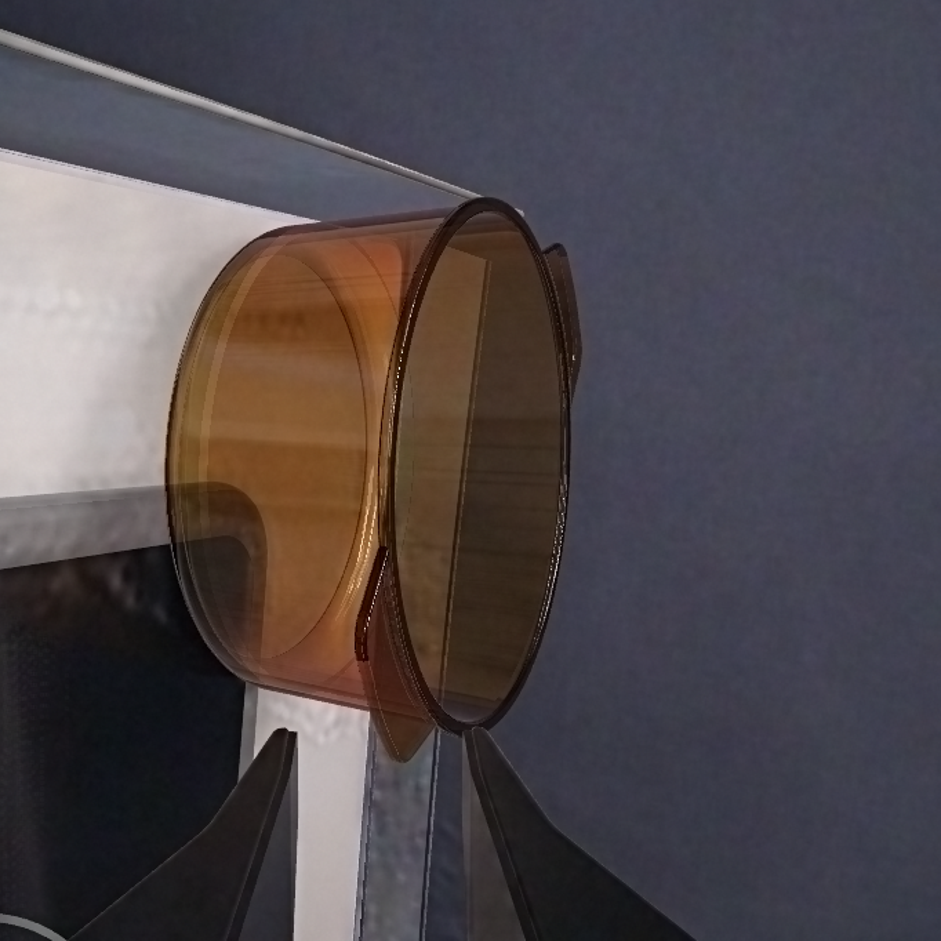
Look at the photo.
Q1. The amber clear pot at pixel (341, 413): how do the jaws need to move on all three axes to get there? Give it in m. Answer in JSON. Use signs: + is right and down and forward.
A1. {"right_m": -0.005, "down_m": -0.042, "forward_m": 0.020}

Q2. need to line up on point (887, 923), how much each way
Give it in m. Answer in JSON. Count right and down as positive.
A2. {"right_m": 0.145, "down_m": 0.128}

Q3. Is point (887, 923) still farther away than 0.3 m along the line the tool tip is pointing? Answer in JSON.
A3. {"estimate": false}

